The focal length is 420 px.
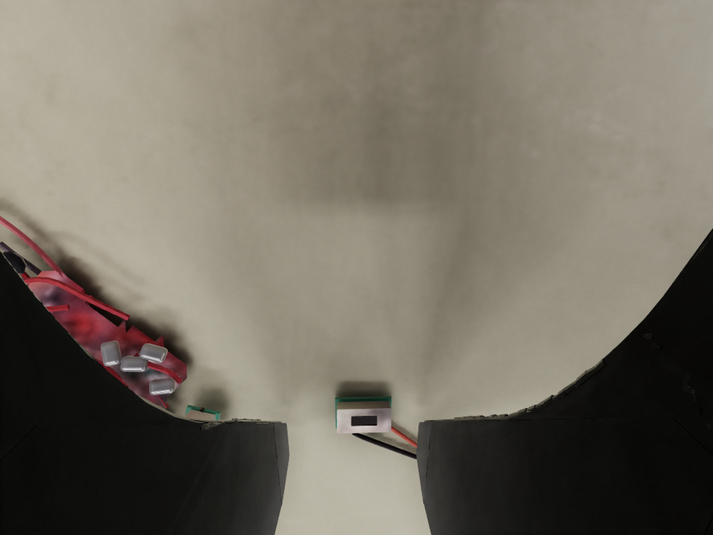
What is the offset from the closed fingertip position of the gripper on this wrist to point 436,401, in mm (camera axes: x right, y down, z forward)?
(25, 1, 13)

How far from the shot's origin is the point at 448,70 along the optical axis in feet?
0.330

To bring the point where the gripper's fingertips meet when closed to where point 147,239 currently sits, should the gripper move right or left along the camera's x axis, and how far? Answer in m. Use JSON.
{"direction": "left", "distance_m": 0.053}

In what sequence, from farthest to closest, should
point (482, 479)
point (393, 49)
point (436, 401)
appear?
point (436, 401)
point (393, 49)
point (482, 479)

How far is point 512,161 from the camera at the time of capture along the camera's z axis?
0.105 m

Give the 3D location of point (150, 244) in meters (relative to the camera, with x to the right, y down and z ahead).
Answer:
(-0.054, -0.006, 0.110)

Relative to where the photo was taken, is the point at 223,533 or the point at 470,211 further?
the point at 470,211

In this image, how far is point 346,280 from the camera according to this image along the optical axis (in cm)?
11.2

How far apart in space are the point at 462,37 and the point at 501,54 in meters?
0.010

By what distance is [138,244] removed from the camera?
0.360 ft

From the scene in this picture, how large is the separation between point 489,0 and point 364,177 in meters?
0.050

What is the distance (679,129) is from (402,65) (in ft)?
0.233

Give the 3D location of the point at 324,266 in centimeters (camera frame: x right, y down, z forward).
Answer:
(-0.8, 0.0, 11.1)

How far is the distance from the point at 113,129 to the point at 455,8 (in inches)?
3.44

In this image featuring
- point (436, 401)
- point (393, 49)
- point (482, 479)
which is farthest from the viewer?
point (436, 401)

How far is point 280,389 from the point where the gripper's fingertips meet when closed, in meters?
0.024

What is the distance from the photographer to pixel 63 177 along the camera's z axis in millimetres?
106

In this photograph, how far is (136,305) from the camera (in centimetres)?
11.4

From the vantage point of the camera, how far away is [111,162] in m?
0.105

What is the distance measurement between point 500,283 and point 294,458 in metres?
0.079

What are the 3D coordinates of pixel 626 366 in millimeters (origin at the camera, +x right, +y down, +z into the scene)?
(20, 7, 31)

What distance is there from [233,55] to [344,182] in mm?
39

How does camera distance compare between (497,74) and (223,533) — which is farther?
(497,74)

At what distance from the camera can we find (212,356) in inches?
4.62

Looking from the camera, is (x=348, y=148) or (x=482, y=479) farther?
(x=348, y=148)

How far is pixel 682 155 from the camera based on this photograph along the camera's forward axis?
0.105m
